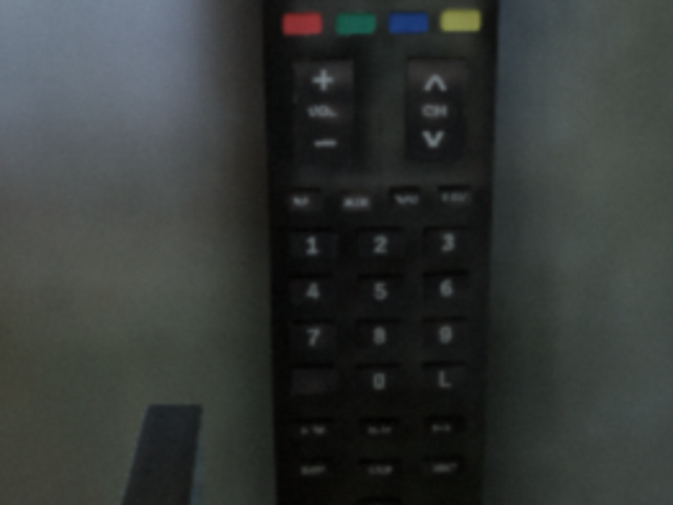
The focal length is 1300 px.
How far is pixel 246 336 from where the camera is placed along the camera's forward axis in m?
0.319

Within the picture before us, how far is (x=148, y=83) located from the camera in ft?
0.980

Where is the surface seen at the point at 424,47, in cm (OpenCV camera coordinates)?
(1.8, -4.2, 27.4)

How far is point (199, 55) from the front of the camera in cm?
29.8

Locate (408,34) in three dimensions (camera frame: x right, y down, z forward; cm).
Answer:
(1.5, -4.5, 27.4)

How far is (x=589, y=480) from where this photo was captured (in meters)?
0.336

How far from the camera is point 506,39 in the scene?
0.300 metres

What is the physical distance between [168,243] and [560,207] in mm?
94

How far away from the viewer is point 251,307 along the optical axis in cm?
31.6

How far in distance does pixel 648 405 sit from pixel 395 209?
0.309ft

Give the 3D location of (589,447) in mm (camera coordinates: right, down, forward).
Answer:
(65, 50, 333)

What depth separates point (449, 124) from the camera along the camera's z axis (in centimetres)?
27.8

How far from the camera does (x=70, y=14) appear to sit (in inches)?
11.54

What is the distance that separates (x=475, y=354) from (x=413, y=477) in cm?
3.4

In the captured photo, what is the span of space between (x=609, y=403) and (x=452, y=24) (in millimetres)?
112

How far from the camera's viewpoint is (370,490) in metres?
0.303
